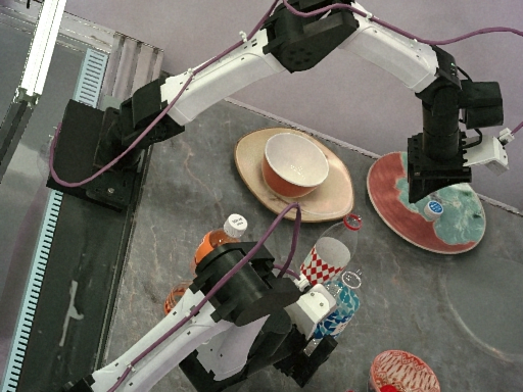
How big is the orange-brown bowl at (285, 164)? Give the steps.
Real size ≈ 11.1 cm
Edges: (267, 140), (315, 188)
Size in pixels = √((315 - 267)² + (188 - 140)²) = 68 px
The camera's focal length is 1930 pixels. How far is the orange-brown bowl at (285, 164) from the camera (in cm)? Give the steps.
Distance from the camera = focal length × real size / size in pixels = 1930 × 11.1 / 68 = 315.0 cm
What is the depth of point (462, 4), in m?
3.14
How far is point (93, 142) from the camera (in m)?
3.02
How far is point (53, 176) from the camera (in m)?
2.89
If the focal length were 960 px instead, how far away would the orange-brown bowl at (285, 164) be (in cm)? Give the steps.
Distance from the camera = focal length × real size / size in pixels = 960 × 11.1 / 68 = 156.7 cm
